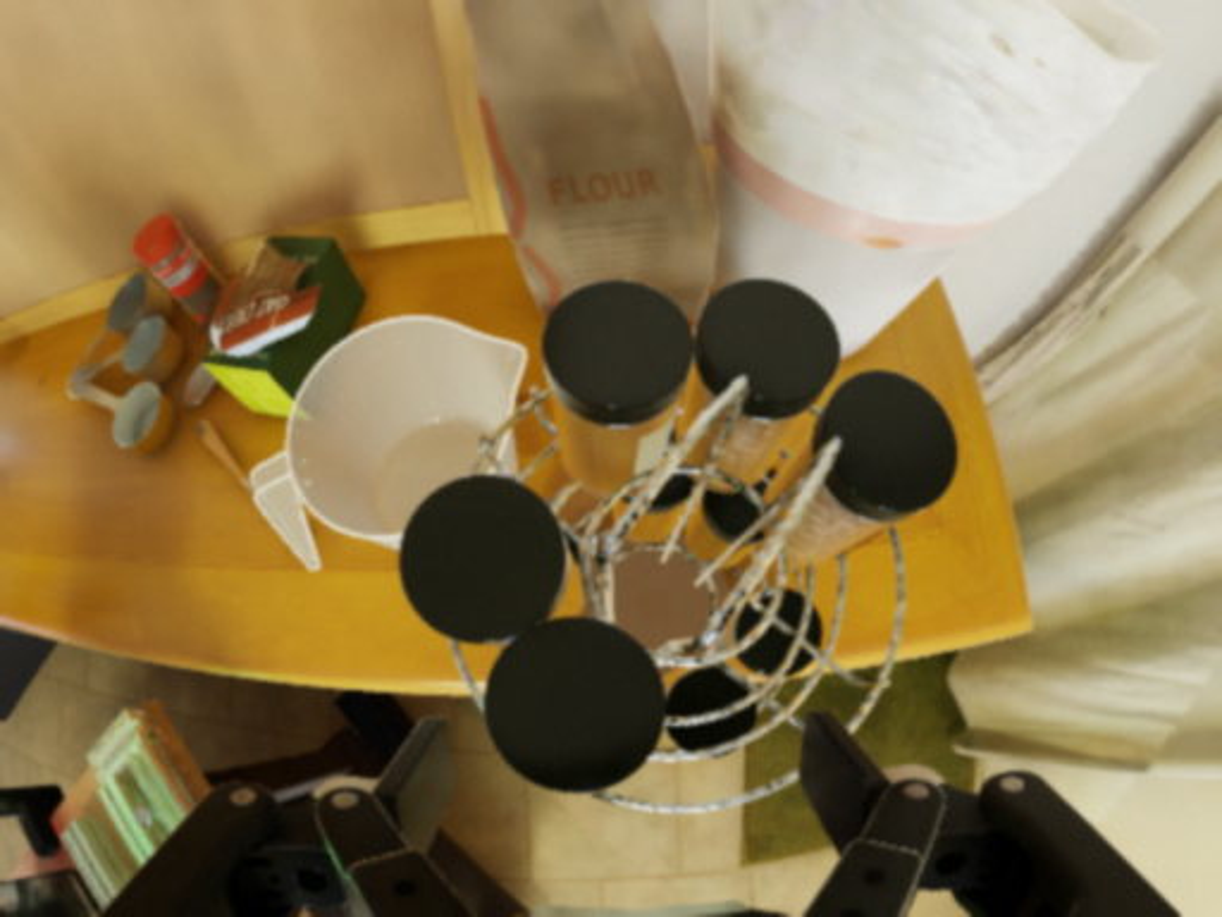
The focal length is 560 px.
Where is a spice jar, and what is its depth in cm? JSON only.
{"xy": [607, 457], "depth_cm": 18.7}
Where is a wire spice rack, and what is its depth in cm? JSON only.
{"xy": [624, 591], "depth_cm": 35.8}
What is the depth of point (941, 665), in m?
1.127
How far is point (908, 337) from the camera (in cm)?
44.3
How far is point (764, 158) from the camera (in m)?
0.258
